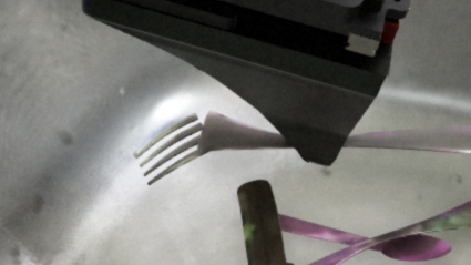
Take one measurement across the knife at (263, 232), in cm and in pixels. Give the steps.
Real span ≈ 2.2 cm
Edge pixels: (245, 238), (281, 227)
Apparent span = √((281 − 245)² + (238 − 227)²) = 38 px
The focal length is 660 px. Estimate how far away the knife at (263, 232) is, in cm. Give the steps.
Distance = focal length × real span / apparent span = 660 × 2.2 / 38 = 38.2 cm
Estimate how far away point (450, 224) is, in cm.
36.5
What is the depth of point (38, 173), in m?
0.406
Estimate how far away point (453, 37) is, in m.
0.392
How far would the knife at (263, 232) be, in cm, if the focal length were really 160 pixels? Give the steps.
Distance = focal length × real span / apparent span = 160 × 2.2 / 38 = 9.3 cm
